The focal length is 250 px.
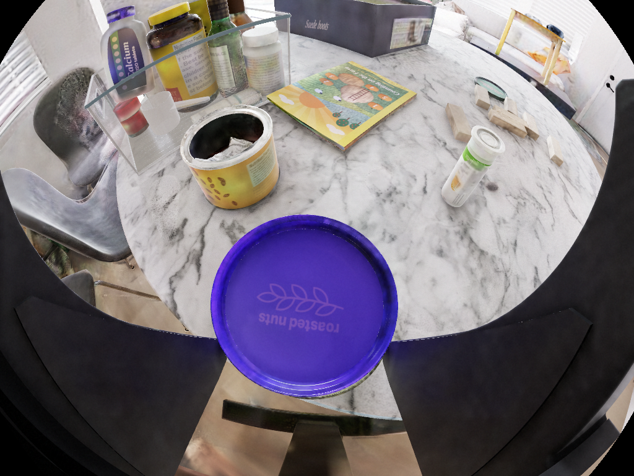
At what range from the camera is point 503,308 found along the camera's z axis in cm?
18.4

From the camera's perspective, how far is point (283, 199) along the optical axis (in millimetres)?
236

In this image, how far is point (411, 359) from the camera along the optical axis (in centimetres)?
7.1

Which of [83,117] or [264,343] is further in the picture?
[83,117]

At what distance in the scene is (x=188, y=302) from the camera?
0.19 m

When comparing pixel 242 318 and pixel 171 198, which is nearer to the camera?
pixel 242 318

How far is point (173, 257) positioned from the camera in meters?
0.21

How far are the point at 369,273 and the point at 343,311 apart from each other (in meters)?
0.02

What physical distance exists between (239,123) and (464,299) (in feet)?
0.91

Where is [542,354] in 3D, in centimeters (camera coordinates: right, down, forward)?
(3.3, 1.7, 2.3)

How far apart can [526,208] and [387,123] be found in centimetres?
21.5

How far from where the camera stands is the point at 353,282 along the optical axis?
11.3 centimetres

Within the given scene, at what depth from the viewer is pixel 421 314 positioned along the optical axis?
18.6cm

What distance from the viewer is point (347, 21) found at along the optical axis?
35.5 cm

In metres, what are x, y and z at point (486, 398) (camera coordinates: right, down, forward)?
(0.033, 0.031, 0.033)

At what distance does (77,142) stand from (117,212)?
2.188ft

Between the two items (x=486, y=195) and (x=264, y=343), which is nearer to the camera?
(x=264, y=343)
